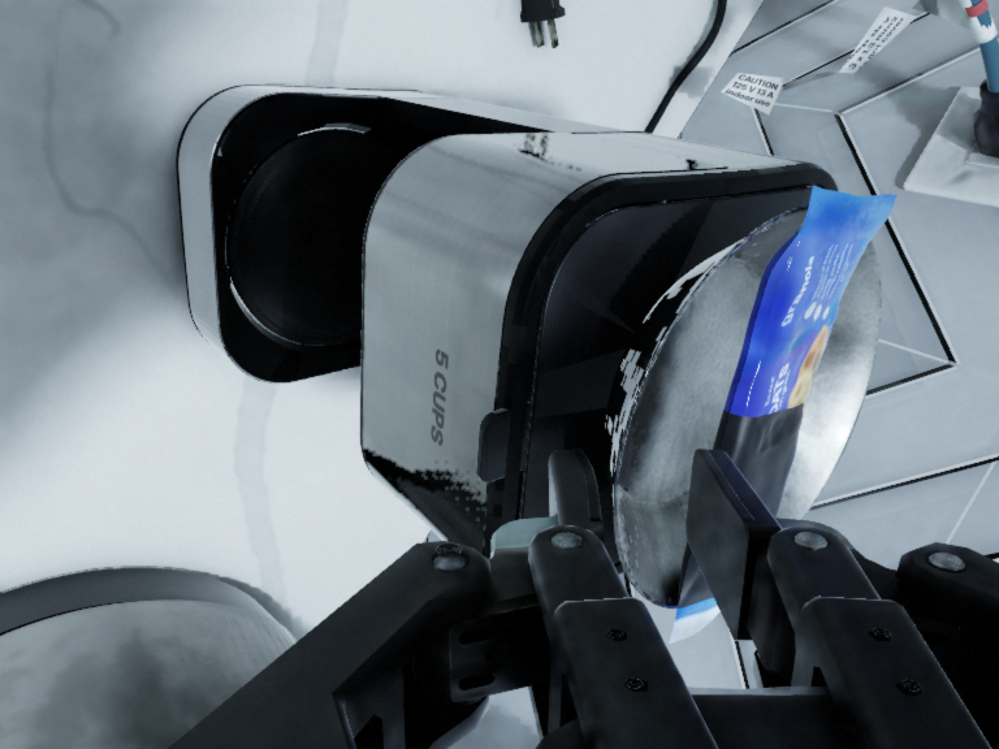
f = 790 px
the blue packet at pixel (800, 308) forward separation from the gripper tips along the gripper's axis = 6.3 centimetres.
the blue packet at pixel (800, 308) lateral offset from jaws = Right 5.7 centimetres.
distance, fingertips to pixel (917, 470) = 32.1 centimetres.
fingertips → pixel (119, 527) = 35.0 centimetres.
